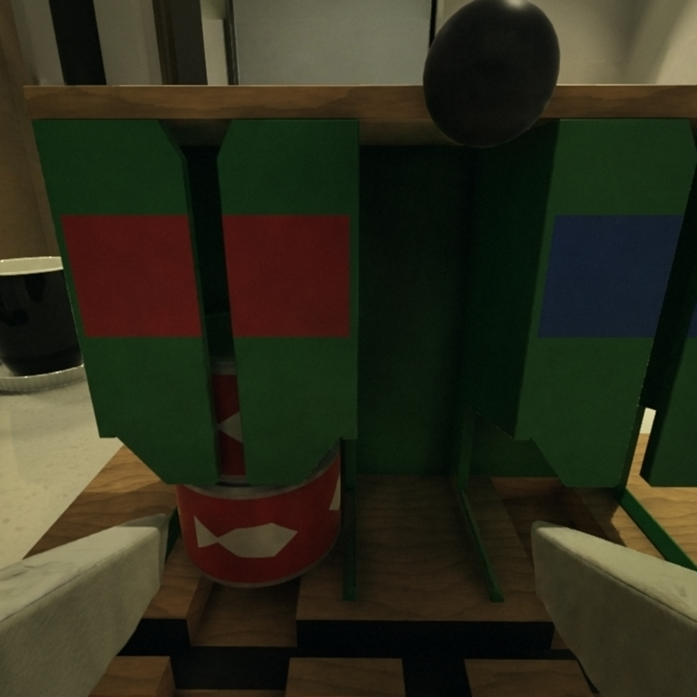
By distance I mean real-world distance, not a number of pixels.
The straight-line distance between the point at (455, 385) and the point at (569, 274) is 8.2 cm.
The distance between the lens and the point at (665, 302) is 14.6 cm.
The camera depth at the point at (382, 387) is 17.5 cm.
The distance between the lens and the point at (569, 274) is 9.8 cm.
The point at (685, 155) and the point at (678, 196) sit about 0.8 cm from each other.
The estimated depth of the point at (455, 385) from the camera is 17.4 cm.
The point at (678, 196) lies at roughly 9.3 cm from the camera.
